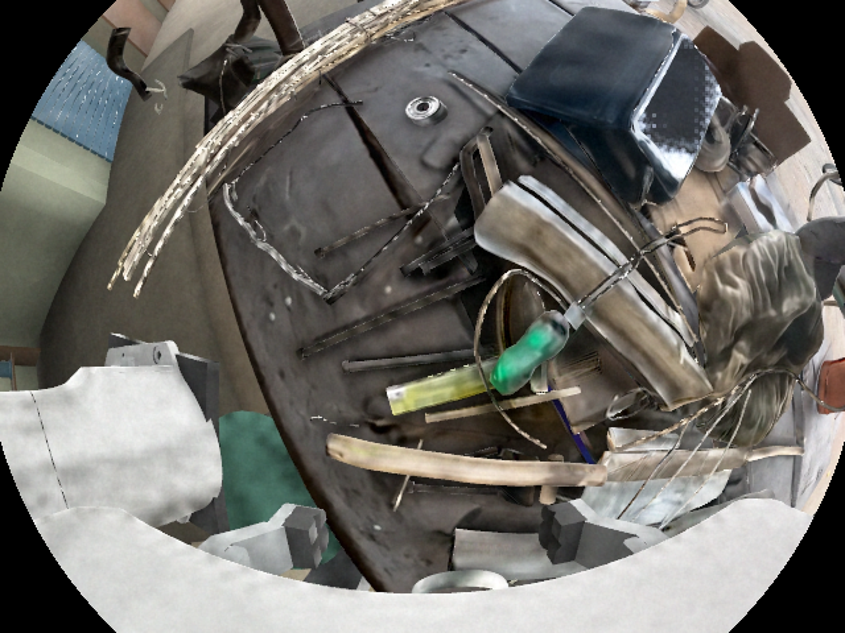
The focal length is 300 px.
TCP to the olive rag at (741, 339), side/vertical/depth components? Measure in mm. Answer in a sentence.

For the tool tip to get to the olive rag at (741, 339), move it 240 millimetres right, 62 millimetres up and 45 millimetres forward.

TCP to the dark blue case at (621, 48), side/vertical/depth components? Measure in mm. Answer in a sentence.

For the tool tip to get to the dark blue case at (621, 48), move it 162 millimetres right, 304 millimetres up and 27 millimetres forward.

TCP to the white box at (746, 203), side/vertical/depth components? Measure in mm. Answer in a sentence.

For the tool tip to get to the white box at (746, 203), move it 280 millimetres right, 178 millimetres up and 37 millimetres forward.

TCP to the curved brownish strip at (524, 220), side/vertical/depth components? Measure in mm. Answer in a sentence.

For the tool tip to get to the curved brownish strip at (524, 220), move it 53 millimetres right, 135 millimetres up and 58 millimetres forward.

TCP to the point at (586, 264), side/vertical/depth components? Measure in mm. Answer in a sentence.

For the tool tip to get to the point at (586, 264), move it 91 millimetres right, 111 millimetres up and 58 millimetres forward.

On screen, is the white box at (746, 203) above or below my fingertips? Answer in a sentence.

The white box at (746, 203) appears above the fingertips in the photo.

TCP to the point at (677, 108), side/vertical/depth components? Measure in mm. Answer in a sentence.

For the tool tip to get to the point at (677, 108), move it 195 millimetres right, 240 millimetres up and 26 millimetres forward.

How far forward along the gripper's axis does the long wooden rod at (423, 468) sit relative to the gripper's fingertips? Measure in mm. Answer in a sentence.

The forward distance from the fingertips along the gripper's pointing direction to the long wooden rod at (423, 468) is 62 millimetres.

